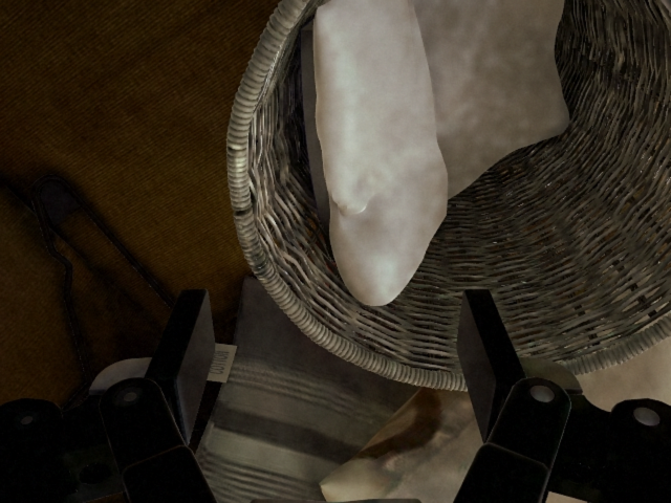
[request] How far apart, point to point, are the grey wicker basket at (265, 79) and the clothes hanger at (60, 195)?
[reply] 402 mm
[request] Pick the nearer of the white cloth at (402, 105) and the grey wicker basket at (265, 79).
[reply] the grey wicker basket
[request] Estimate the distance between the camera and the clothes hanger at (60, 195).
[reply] 586 mm
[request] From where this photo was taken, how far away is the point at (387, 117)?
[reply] 313 mm
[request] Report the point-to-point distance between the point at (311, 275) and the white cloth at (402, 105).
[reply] 114 mm
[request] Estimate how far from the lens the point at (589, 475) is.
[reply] 118 mm
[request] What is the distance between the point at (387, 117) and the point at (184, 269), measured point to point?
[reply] 400 mm
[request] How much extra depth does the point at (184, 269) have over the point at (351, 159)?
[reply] 338 mm
